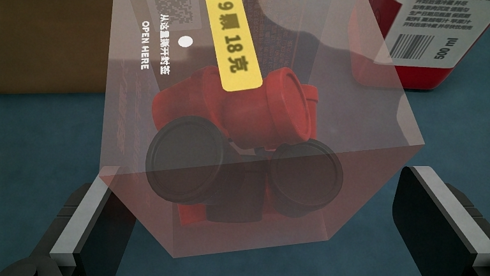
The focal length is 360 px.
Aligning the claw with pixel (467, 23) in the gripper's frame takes 104mm right and 34mm up.
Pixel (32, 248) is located 135mm from the end effector's fingertips.
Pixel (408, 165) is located 122mm from the end effector's fingertips.
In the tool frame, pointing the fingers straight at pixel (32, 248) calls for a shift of 114mm left and 66mm down.
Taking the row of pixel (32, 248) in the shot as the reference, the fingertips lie above it.
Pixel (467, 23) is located 137mm from the end effector's fingertips.
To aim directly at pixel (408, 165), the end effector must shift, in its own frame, down.
